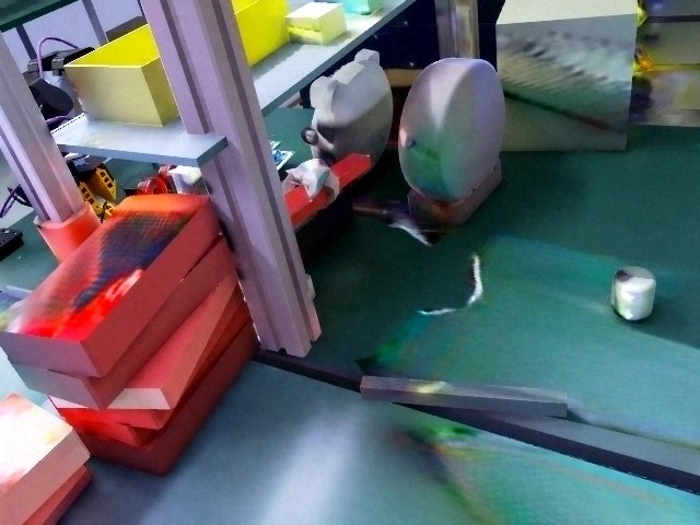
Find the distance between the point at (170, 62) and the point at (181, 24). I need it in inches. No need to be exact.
2 inches
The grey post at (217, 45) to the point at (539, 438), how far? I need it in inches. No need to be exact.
23 inches
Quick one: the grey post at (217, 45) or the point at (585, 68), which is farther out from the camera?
The point at (585, 68)
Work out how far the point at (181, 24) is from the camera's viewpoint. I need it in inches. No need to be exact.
25 inches
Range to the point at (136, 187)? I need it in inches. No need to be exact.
51 inches
